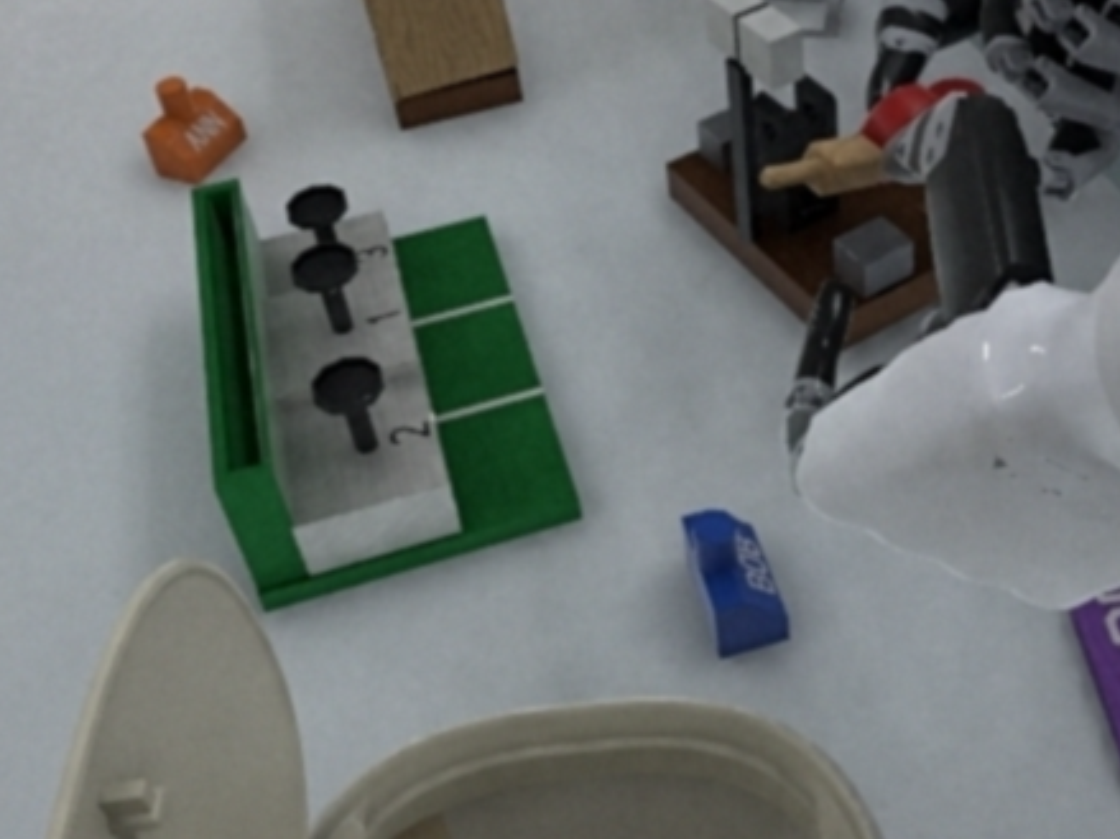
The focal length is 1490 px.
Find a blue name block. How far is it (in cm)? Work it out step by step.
Location: (728, 582)
Endpoints: (709, 510), (757, 648)
Size in the image = sqrt((757 - 709)^2 + (648 - 510)^2) = 146 px
Actual size ≈ 4.9 cm
Depth = focal length * actual size / size in the image = 1490 * 4.9 / 146 = 50.0 cm
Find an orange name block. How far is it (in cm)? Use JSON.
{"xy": [205, 133], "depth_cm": 70.7}
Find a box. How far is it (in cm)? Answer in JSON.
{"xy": [452, 65], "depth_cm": 71.1}
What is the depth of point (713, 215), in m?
0.634
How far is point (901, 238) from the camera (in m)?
0.580
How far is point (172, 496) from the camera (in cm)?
55.4
